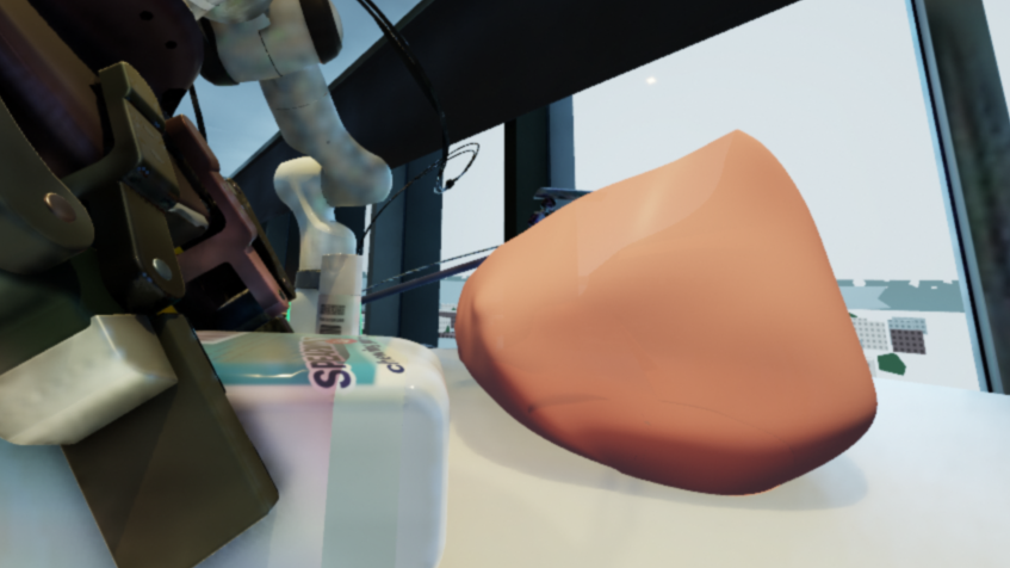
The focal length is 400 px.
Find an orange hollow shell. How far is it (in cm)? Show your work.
Location: (619, 302)
Opposite edges: (510, 415), (834, 274)
Size in pixels = √((834 − 510)² + (415 − 274)²) = 353 px
Real size ≈ 16.1 cm
Depth = focal length × real size ÷ size in pixels = 400 × 16.1 ÷ 353 = 18.2 cm
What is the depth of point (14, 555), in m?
0.07
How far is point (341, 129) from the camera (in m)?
0.76
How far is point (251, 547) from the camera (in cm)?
6.7
